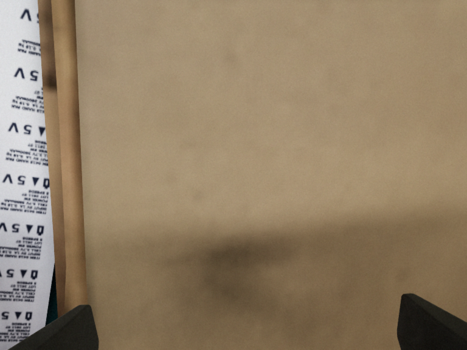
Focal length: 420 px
Input: Tell me if the tool tip is pointed at the spot at x=291, y=339 with no more than 0.04 m of miss.
a. No
b. Yes
Output: a.
Input: How much do the fingers need to go left or right to get in line with the spot at x=354, y=316?
a. right: 0.049 m
b. left: 0.049 m
Output: a.
Input: In this image, is the spot at x=289, y=261 less than 0.1 m from the tips of the fingers?
a. Yes
b. No
Output: a.
